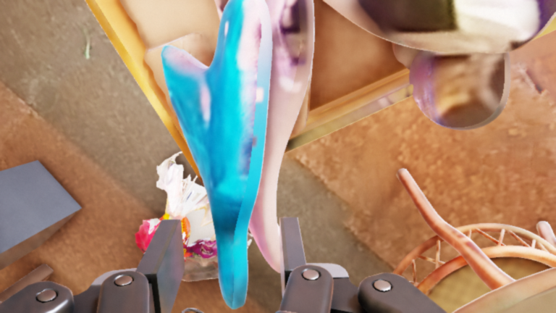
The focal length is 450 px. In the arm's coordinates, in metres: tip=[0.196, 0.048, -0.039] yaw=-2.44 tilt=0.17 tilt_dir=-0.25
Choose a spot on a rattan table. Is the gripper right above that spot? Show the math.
Rattan table: at (528, 287)
Going straight down, the gripper lands at: (233, 237)
Error right in the picture ≈ 0.190 m
Error up in the picture ≈ -0.091 m
Picture right, in the arm's axes = (cos(yaw), sin(yaw)) = (cos(-2.44), sin(-2.44)) = (-0.764, -0.645)
Picture up, in the arm's axes = (-sin(yaw), cos(yaw)) = (0.645, -0.764)
Move = error right × picture right + error up × picture up = 0.190 × (-0.764, -0.645) + (-0.091) × (0.645, -0.764) = (-0.204, -0.053) m
Goal = tip + move = (0.196, 0.048) + (-0.204, -0.053) = (-0.008, -0.005) m
Length of the move = √((-0.204)² + (-0.053)²) = 0.211 m
Lined up (within 0.02 m)? 0.211 ≥ 0.02, so no
